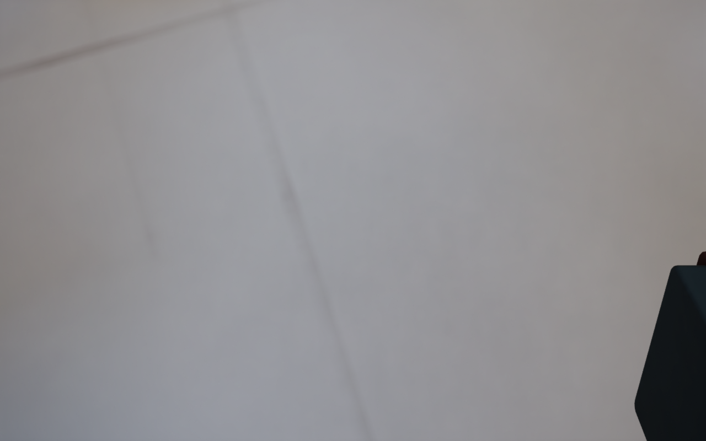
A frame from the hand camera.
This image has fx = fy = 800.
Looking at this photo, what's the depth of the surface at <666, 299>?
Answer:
approximately 7.7 cm
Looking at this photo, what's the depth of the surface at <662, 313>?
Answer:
approximately 7.8 cm
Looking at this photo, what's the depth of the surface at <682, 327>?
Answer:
approximately 7.3 cm
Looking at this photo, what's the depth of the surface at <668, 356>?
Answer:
approximately 7.6 cm
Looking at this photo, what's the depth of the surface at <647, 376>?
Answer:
approximately 8.2 cm
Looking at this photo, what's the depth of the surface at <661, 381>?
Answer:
approximately 7.8 cm
